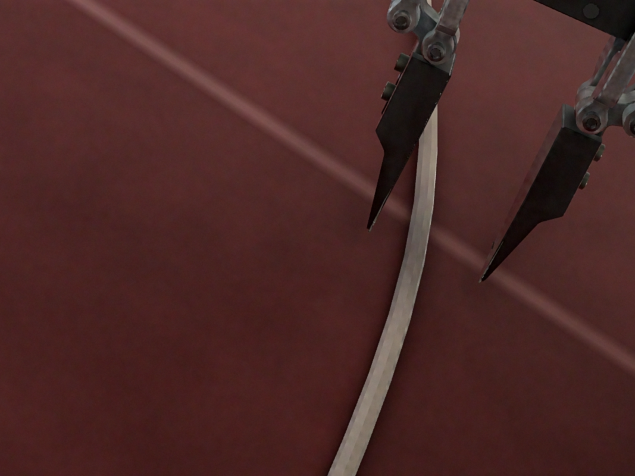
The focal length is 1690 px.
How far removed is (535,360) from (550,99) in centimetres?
15.7

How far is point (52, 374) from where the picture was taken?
17.48 inches

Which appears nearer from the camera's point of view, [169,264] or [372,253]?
[169,264]

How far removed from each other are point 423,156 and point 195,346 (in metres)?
0.137

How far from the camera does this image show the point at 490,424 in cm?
49.1

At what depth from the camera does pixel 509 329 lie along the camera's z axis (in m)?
0.528

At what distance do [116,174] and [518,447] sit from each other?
0.483ft

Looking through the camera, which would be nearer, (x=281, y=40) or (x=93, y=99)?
(x=93, y=99)

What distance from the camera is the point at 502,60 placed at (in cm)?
65.7

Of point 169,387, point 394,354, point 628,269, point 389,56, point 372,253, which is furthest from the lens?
point 389,56

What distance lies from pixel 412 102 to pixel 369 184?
0.072 meters

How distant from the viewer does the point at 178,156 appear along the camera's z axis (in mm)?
536

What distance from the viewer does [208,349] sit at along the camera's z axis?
0.473 m

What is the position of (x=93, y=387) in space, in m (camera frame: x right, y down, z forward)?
(-0.059, 0.040, 0.446)

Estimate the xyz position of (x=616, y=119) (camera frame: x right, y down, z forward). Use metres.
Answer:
(0.087, -0.034, 0.492)

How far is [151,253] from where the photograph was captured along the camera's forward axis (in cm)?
49.5

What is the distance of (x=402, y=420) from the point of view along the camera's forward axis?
478 mm
